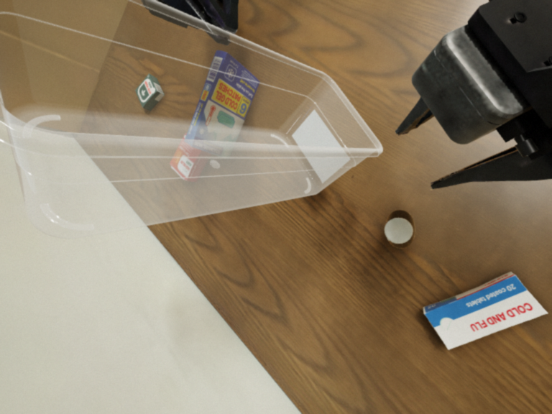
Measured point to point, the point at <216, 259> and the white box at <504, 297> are 19 inches apart.
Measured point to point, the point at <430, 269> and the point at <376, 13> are 17 inches apart.
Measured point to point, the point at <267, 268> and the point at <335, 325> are 6 inches apart.
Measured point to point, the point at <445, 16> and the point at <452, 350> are 19 inches apart.
